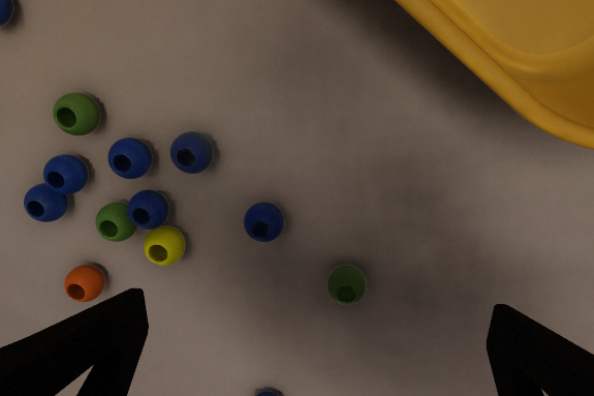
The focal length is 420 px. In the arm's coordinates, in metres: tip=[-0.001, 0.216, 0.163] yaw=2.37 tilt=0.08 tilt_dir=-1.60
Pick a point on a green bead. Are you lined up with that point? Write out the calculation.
Green bead: at (117, 230)
Going straight down, the gripper lands at: (332, 187)
Offset right in the picture: about -0.103 m
Offset up in the picture: about -0.025 m
Picture right, in the arm's axes = (cos(yaw), sin(yaw)) = (cos(2.37), sin(2.37)) = (-0.717, 0.697)
Picture up, in the arm's axes = (-sin(yaw), cos(yaw)) = (-0.697, -0.717)
Move = offset right * picture right + offset up * picture up = -0.103 * (-0.717, 0.697) + (-0.025) * (-0.697, -0.717) = (0.091, -0.054) m
Goal = tip + move = (-0.001, 0.216) + (0.091, -0.054) = (0.090, 0.162) m
Distance to move = sqrt(0.091^2 + (-0.054)^2) = 0.106 m
Lined up (within 0.02 m)? 0.106 >= 0.02, so no
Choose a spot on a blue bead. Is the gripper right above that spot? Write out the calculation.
Blue bead: at (273, 220)
Going straight down, the gripper lands at: (332, 187)
Offset right in the picture: about -0.026 m
Offset up in the picture: about -0.012 m
Picture right, in the arm's axes = (cos(yaw), sin(yaw)) = (cos(2.37), sin(2.37)) = (-0.717, 0.697)
Picture up, in the arm's axes = (-sin(yaw), cos(yaw)) = (-0.697, -0.717)
Move = offset right * picture right + offset up * picture up = -0.026 * (-0.717, 0.697) + (-0.012) * (-0.697, -0.717) = (0.027, -0.010) m
Goal = tip + move = (-0.001, 0.216) + (0.027, -0.010) = (0.026, 0.206) m
Distance to move = sqrt(0.027^2 + (-0.010)^2) = 0.029 m
Lined up (within 0.02 m)? 0.029 >= 0.02, so no
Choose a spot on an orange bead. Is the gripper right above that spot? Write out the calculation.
Orange bead: at (77, 282)
Going straight down, the gripper lands at: (332, 187)
Offset right in the picture: about -0.123 m
Offset up in the picture: about -0.051 m
Picture right, in the arm's axes = (cos(yaw), sin(yaw)) = (cos(2.37), sin(2.37)) = (-0.717, 0.697)
Picture up, in the arm's axes = (-sin(yaw), cos(yaw)) = (-0.697, -0.717)
Move = offset right * picture right + offset up * picture up = -0.123 * (-0.717, 0.697) + (-0.051) * (-0.697, -0.717) = (0.124, -0.049) m
Goal = tip + move = (-0.001, 0.216) + (0.124, -0.049) = (0.123, 0.167) m
Distance to move = sqrt(0.124^2 + (-0.049)^2) = 0.133 m
Lined up (within 0.02 m)? 0.133 >= 0.02, so no
